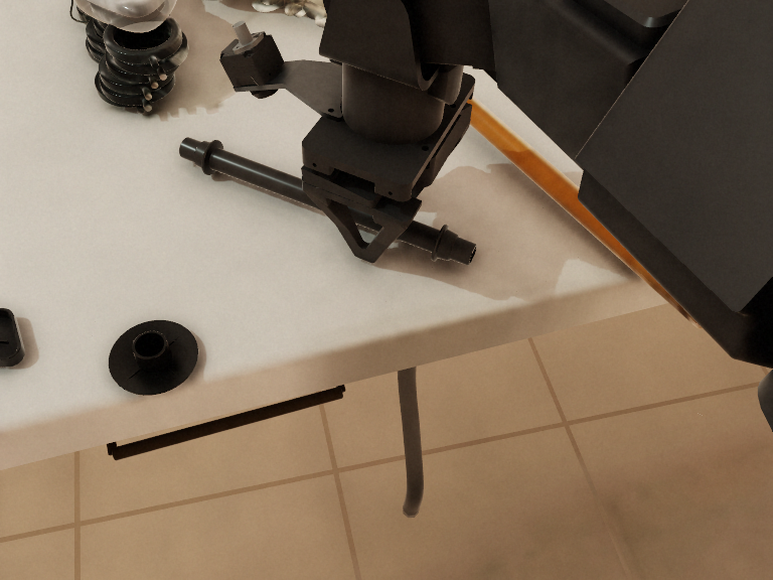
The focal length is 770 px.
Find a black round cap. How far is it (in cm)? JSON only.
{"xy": [142, 360], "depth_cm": 43.1}
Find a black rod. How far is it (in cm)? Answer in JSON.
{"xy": [250, 168], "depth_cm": 51.9}
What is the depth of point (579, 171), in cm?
56.1
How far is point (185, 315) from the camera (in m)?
0.47
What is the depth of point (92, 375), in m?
0.44
